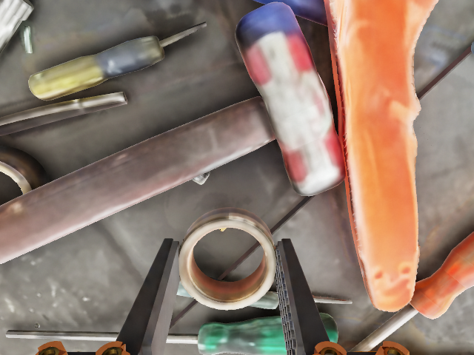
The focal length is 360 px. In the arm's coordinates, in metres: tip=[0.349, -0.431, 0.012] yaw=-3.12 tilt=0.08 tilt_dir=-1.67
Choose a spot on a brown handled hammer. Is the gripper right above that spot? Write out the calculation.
Brown handled hammer: pixel (23, 226)
Going straight down, the gripper lands at: (228, 217)
Gap right in the picture ≈ -0.107 m
Gap up in the picture ≈ 0.011 m (measured in the arm's xy plane; from this camera angle, the point appears below the landing spot)
Picture right, in the arm's axes = (cos(yaw), sin(yaw)) = (cos(-3.12), sin(-3.12)) = (-1.000, -0.022)
Picture up, in the arm's axes = (-sin(yaw), cos(yaw)) = (0.022, -1.000)
Move = gap right × picture right + gap up × picture up = -0.107 × (-1.000, -0.022) + 0.011 × (0.022, -1.000) = (0.107, -0.009) m
Goal = tip + move = (0.349, -0.431) + (0.107, -0.009) = (0.456, -0.440) m
Length of the move = √(0.107² + (-0.009)²) = 0.107 m
Lined up (within 0.02 m)? 0.107 ≥ 0.02, so no
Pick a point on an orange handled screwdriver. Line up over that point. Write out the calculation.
Orange handled screwdriver: pixel (456, 271)
Going straight down, the gripper lands at: (228, 217)
Gap right in the picture ≈ 0.134 m
Gap up in the picture ≈ -0.025 m
Picture right, in the arm's axes = (cos(yaw), sin(yaw)) = (cos(-3.12), sin(-3.12)) = (-1.000, -0.022)
Picture up, in the arm's axes = (-sin(yaw), cos(yaw)) = (0.022, -1.000)
Move = gap right × picture right + gap up × picture up = 0.134 × (-1.000, -0.022) + (-0.025) × (0.022, -1.000) = (-0.135, 0.022) m
Goal = tip + move = (0.349, -0.431) + (-0.135, 0.022) = (0.214, -0.409) m
Length of the move = √((-0.135)² + 0.022²) = 0.137 m
Lined up before moving (within 0.02 m)? 0.137 ≥ 0.02, so no
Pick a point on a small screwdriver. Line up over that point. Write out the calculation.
Small screwdriver: pixel (104, 63)
Going straight down, the gripper lands at: (228, 217)
Gap right in the picture ≈ -0.064 m
Gap up in the picture ≈ 0.091 m
Picture right, in the arm's axes = (cos(yaw), sin(yaw)) = (cos(-3.12), sin(-3.12)) = (-1.000, -0.022)
Picture up, in the arm's axes = (-sin(yaw), cos(yaw)) = (0.022, -1.000)
Move = gap right × picture right + gap up × picture up = -0.064 × (-1.000, -0.022) + 0.091 × (0.022, -1.000) = (0.066, -0.090) m
Goal = tip + move = (0.349, -0.431) + (0.066, -0.090) = (0.415, -0.521) m
Length of the move = √(0.066² + (-0.090)²) = 0.112 m
Lined up before moving (within 0.02 m)? 0.112 ≥ 0.02, so no
